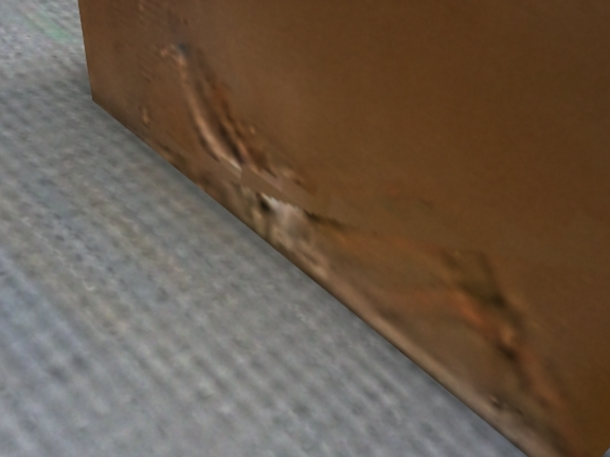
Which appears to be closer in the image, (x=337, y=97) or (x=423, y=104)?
(x=423, y=104)

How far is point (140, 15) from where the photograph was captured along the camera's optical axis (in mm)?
302

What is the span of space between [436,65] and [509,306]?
3.12 inches

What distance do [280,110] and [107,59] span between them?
11.4 centimetres

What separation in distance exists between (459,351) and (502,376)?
1.7 centimetres

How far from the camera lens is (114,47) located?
327 mm

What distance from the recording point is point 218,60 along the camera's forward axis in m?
0.28

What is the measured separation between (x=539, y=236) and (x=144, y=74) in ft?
0.63

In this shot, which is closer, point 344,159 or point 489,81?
point 489,81

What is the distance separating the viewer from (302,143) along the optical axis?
265 mm

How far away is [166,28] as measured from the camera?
293 millimetres

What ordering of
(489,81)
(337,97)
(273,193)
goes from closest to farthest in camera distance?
(489,81) < (337,97) < (273,193)

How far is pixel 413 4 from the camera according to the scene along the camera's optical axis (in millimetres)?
208

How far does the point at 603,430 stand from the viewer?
0.22 metres

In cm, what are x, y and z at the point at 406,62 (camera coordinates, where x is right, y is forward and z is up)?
(3.1, 21.8, 5.0)

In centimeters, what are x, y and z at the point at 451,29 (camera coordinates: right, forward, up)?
(4.2, 20.2, 5.6)

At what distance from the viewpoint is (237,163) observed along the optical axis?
29.9cm

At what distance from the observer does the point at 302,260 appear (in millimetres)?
294

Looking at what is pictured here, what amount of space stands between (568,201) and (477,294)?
0.163ft

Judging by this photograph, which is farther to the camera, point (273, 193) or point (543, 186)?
point (273, 193)

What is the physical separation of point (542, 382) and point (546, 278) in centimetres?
3.8

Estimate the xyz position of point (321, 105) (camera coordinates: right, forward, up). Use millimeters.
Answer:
(6, 250, 43)

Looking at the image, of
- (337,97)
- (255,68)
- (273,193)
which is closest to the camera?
(337,97)
